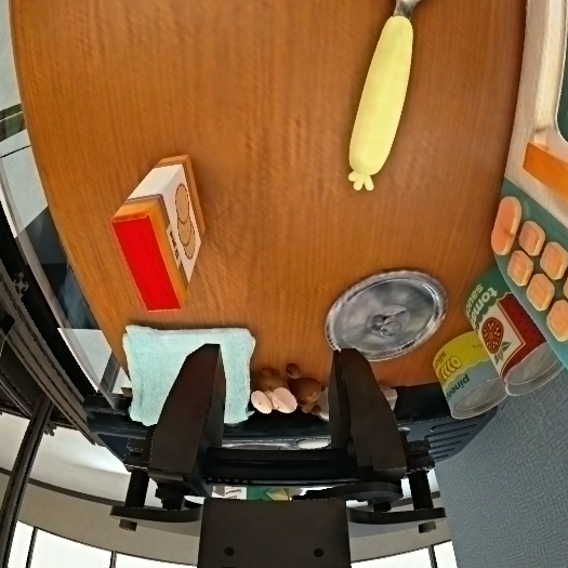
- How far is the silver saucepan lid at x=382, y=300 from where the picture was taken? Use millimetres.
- 236 mm
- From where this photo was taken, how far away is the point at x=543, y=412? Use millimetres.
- 251 mm
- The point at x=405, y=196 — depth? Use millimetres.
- 185 mm
